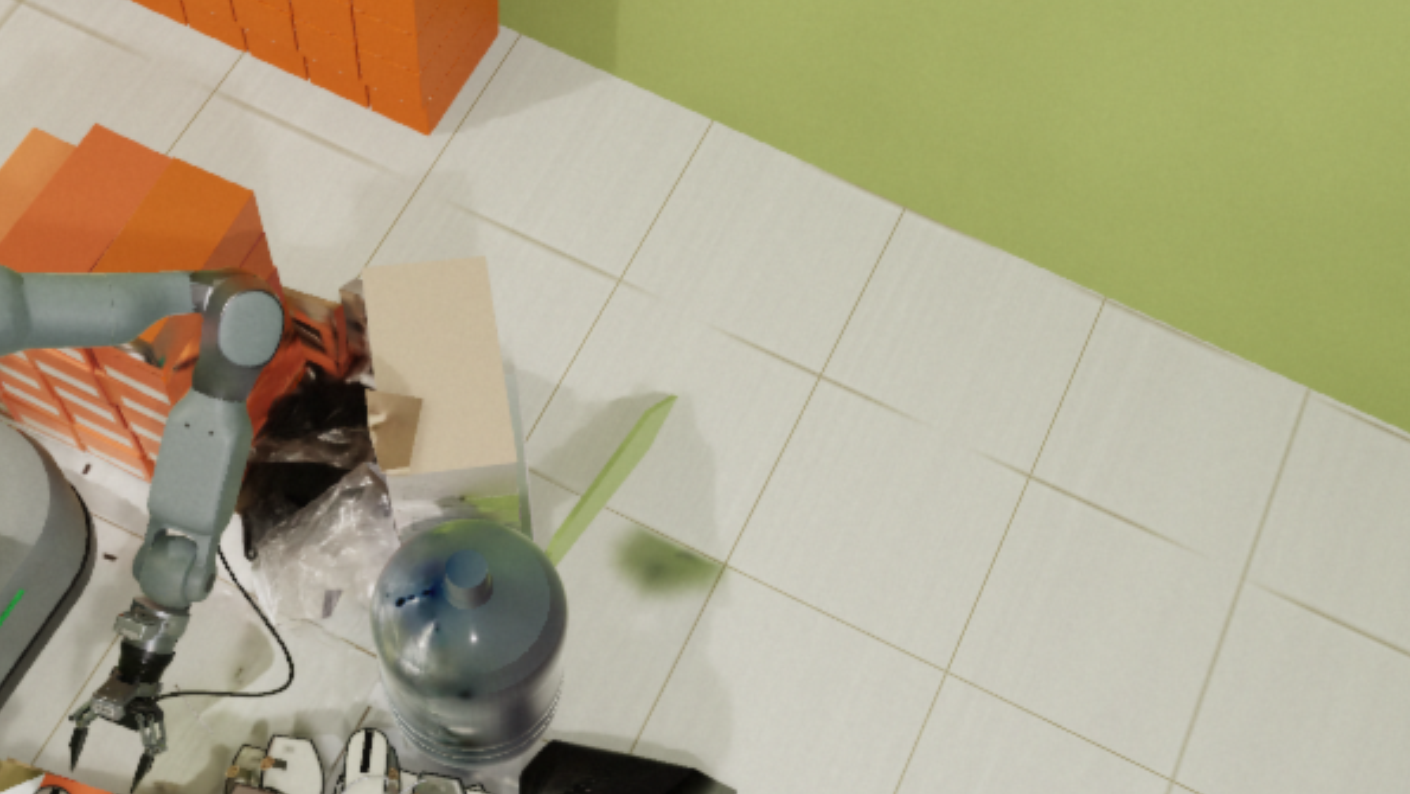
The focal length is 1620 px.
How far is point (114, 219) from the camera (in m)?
2.142
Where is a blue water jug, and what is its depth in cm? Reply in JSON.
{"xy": [439, 634], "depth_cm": 211.9}
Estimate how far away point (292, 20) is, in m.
2.768
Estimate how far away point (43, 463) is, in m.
2.322
